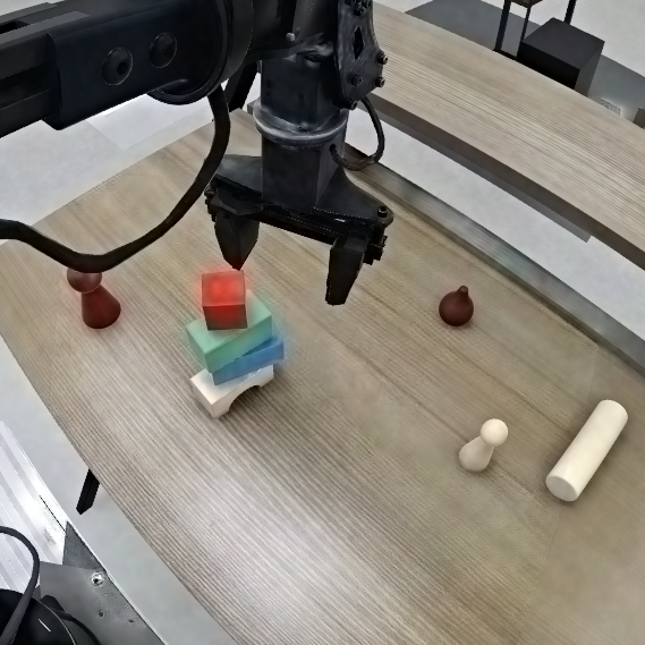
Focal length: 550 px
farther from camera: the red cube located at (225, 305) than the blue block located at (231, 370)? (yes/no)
No

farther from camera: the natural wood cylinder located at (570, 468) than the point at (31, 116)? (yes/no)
Yes

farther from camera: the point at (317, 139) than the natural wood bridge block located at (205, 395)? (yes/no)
No

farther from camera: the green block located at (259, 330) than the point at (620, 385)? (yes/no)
No

